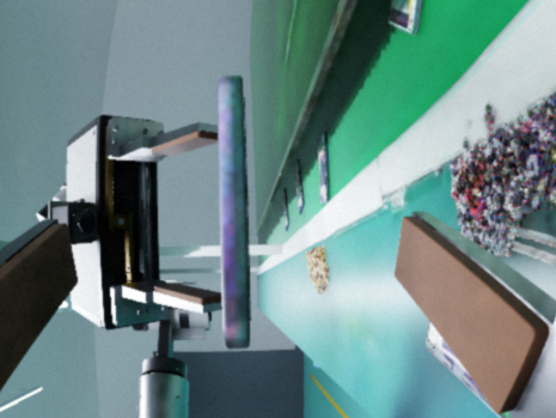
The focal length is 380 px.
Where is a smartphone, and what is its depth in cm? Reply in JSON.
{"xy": [230, 288], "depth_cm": 9.9}
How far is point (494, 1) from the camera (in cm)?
21.1
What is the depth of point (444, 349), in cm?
29.0
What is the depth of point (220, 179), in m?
0.098
